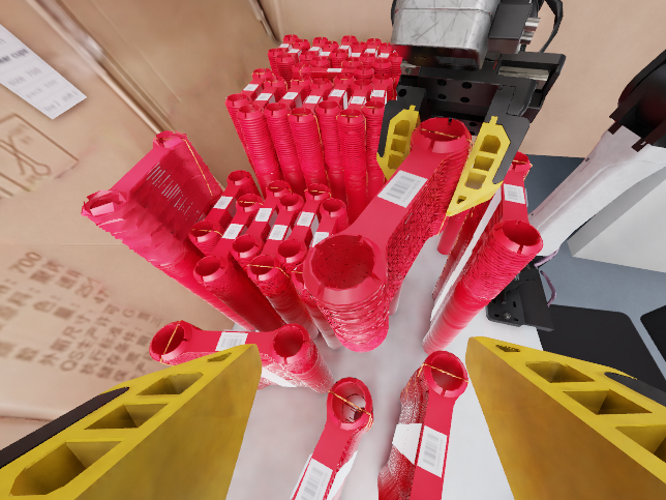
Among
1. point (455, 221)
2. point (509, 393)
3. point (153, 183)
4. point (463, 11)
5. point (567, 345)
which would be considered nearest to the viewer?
point (509, 393)

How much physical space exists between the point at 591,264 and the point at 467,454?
1.68 metres

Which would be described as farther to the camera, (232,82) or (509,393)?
(232,82)

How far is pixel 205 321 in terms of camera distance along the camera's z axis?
46.6cm

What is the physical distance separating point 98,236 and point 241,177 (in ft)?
0.65

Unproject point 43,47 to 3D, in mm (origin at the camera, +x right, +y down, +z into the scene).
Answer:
(-328, -237, 323)

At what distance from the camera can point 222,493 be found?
7.3 cm

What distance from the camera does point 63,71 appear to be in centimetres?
33.6

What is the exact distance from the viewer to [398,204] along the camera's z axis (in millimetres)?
122

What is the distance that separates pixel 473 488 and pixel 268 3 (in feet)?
3.65

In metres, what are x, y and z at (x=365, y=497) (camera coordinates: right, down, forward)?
(0.054, 0.347, 0.339)

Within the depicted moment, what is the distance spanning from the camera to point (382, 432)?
1.245 feet

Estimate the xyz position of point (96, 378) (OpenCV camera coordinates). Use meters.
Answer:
(-0.286, 0.160, 0.342)

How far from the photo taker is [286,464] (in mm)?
373

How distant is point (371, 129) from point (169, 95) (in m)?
0.36

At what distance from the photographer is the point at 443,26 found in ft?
0.31

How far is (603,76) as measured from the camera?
0.59m

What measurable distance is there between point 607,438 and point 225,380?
0.286 feet

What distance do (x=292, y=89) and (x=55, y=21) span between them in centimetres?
27.7

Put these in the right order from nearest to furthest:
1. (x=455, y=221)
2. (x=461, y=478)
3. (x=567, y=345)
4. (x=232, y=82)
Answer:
(x=461, y=478) → (x=455, y=221) → (x=232, y=82) → (x=567, y=345)

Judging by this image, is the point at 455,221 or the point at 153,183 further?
the point at 455,221

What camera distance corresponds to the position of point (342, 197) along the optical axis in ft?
1.48

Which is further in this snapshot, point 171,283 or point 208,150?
point 208,150
